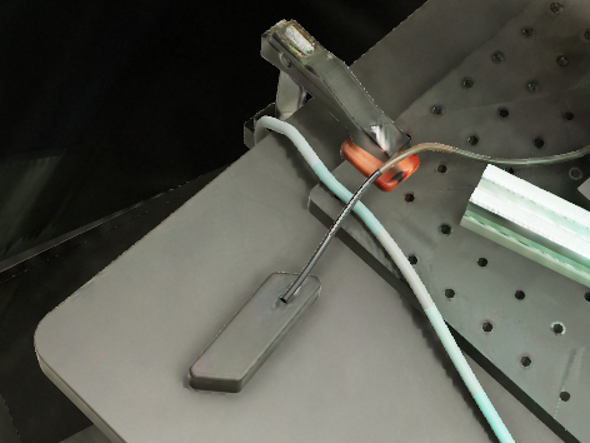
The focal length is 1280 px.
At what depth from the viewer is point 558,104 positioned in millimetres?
691

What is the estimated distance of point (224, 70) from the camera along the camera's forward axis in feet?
3.550

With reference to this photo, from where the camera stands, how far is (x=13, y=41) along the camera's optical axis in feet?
3.003

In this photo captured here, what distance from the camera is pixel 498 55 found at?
2.312 feet

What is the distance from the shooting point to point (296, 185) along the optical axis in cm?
67.0

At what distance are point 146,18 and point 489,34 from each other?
33.0 centimetres

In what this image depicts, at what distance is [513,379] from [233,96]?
1.864 ft

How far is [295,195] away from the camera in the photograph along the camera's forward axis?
0.667 metres

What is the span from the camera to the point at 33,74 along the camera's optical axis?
958 millimetres

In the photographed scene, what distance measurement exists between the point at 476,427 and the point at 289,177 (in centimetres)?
16.4

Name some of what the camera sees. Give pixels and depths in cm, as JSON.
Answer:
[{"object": "black hub", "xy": [271, 315], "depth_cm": 61.4}]

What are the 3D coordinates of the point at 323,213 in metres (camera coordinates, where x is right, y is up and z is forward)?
(0.014, 0.004, 0.651)

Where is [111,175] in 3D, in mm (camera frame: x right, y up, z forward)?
(-161, 40, 1136)

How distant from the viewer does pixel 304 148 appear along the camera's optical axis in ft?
2.163

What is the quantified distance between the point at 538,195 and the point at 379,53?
13.6cm
